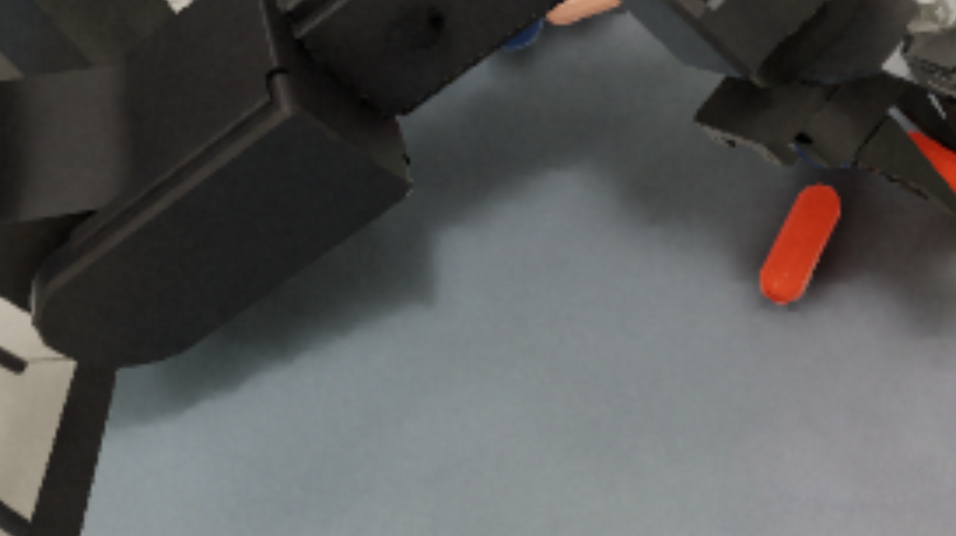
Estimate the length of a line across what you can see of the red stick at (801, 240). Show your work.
Real span ≈ 5.5 cm
Endpoints: (772, 300), (829, 186)
Apparent span = √((829 − 772)² + (300 − 186)²) = 127 px
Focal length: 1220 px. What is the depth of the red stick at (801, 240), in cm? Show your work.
Distance = focal length × real span ÷ apparent span = 1220 × 5.5 ÷ 127 = 52.8 cm
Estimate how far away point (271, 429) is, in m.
0.559
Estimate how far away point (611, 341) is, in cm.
53.2
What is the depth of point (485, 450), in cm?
52.1
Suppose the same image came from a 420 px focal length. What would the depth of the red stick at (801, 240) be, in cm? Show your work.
Distance = focal length × real span ÷ apparent span = 420 × 5.5 ÷ 127 = 18.2 cm
